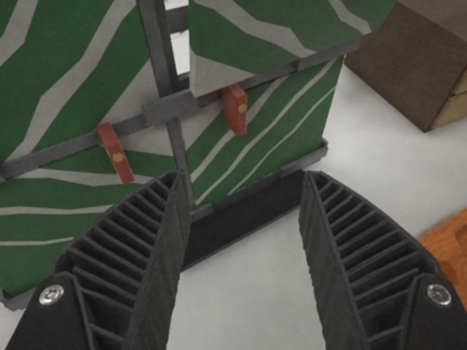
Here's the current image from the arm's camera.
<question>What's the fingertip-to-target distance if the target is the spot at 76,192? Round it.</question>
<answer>15 cm</answer>
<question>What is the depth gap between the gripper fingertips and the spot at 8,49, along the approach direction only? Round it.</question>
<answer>6 cm</answer>
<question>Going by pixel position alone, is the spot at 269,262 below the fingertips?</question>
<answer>yes</answer>
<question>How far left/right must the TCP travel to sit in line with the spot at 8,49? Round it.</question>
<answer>left 10 cm</answer>
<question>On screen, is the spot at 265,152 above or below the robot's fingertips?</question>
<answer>above</answer>
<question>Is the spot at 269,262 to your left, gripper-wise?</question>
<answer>no</answer>
